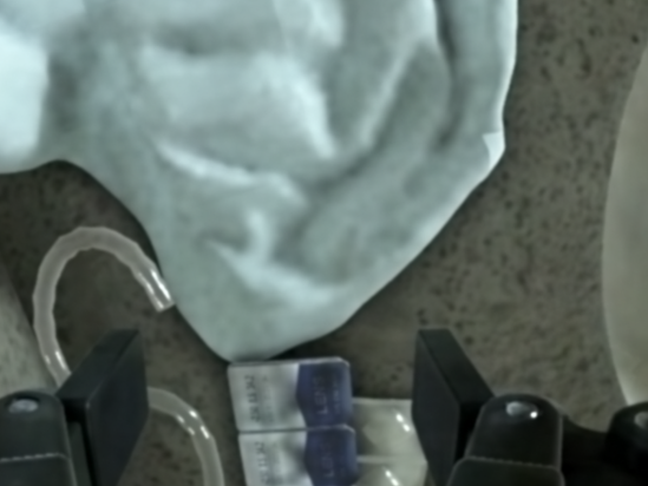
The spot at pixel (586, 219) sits 23 cm from the camera.
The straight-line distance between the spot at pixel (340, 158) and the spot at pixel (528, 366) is 12 cm.
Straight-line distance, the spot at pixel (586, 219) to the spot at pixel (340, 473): 14 cm.
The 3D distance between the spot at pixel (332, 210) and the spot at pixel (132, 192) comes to 7 cm.
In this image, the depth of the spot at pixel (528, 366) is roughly 24 cm.
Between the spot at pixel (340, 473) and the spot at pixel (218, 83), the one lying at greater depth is the spot at pixel (340, 473).
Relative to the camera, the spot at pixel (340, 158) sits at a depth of 19 cm.
